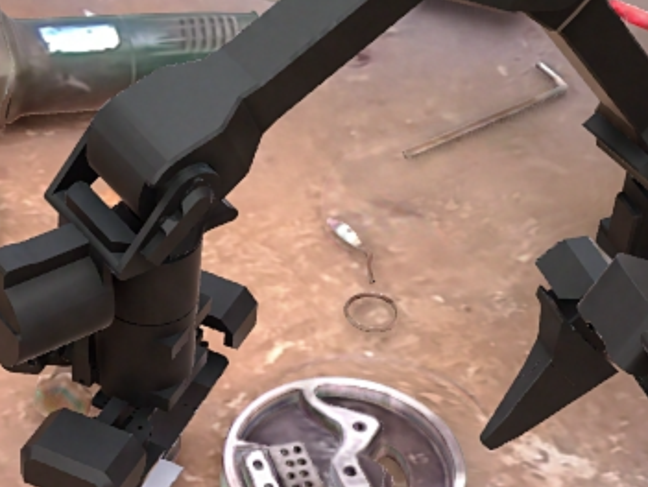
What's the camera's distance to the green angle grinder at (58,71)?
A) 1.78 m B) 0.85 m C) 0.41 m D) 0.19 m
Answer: A) 1.78 m
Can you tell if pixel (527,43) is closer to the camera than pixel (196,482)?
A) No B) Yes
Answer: A) No
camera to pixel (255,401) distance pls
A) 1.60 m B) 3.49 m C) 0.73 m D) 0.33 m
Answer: A) 1.60 m
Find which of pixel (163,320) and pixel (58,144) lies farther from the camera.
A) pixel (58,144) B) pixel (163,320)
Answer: A) pixel (58,144)
